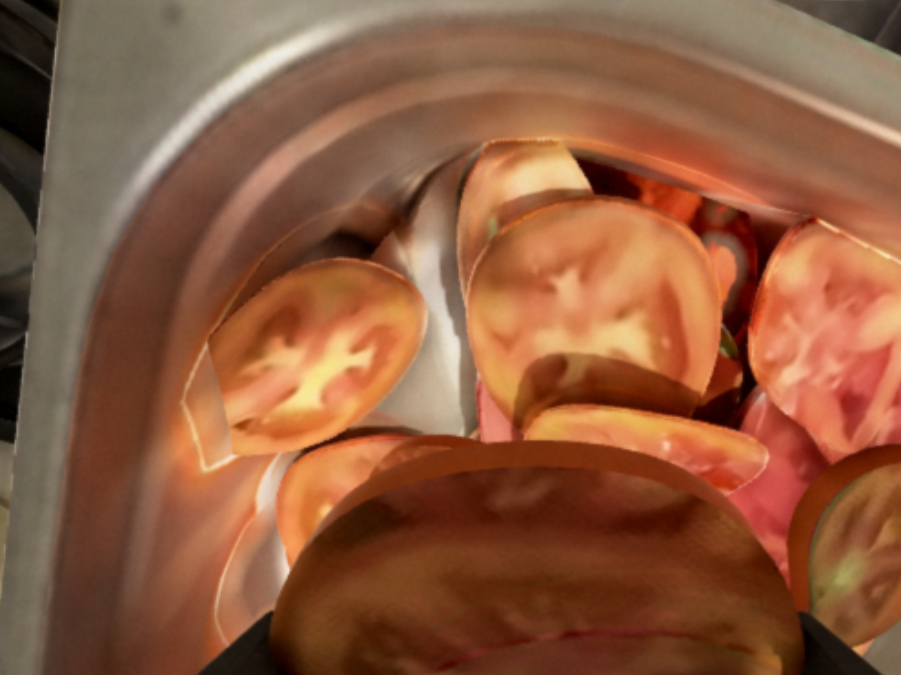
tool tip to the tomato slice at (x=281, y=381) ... 10.4cm
